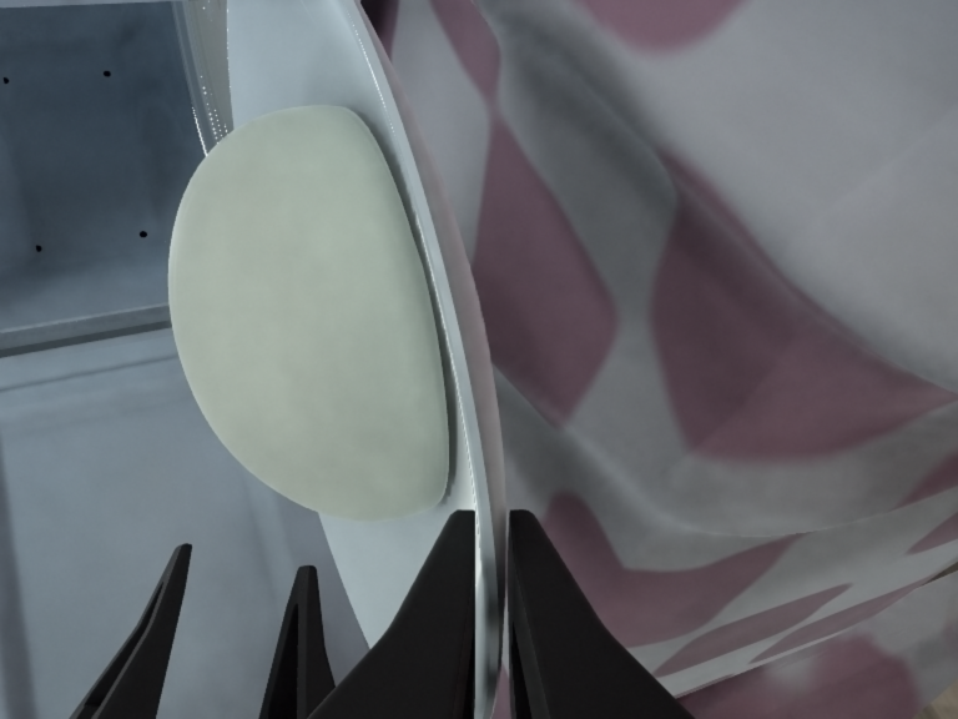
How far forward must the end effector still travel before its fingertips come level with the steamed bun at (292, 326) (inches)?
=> 0.8 in
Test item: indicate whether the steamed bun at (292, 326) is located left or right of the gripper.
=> Left
